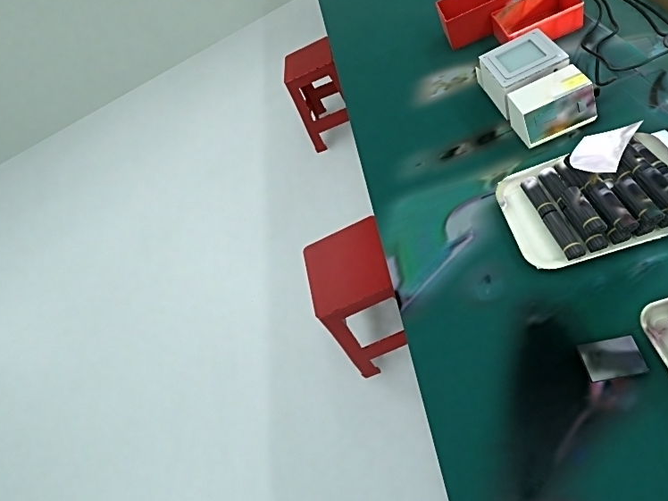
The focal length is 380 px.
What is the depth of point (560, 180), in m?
0.690
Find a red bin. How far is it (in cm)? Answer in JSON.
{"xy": [467, 24], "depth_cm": 101.2}
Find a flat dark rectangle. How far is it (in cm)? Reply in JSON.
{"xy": [611, 367], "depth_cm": 52.4}
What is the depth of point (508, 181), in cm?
75.0
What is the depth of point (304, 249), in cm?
133.2
